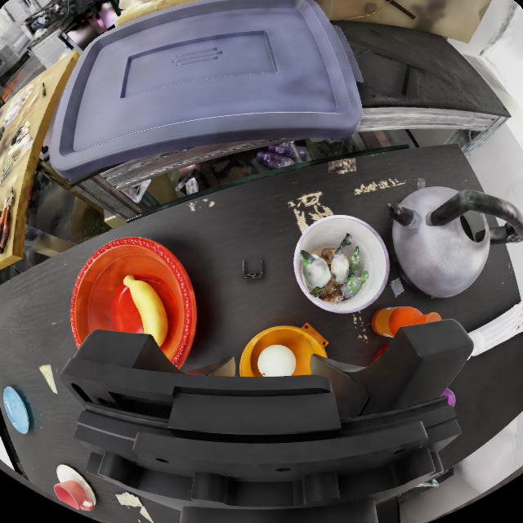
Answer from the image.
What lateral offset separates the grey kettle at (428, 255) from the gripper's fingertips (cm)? Right: 16.5 cm
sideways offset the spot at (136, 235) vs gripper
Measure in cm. Left: 17.9 cm
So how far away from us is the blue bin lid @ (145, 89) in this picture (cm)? Approx. 22.2 cm
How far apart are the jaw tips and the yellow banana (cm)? Approx. 16.3 cm
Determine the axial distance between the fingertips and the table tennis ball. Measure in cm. Approx. 4.7 cm
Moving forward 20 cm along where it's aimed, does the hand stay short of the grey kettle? No
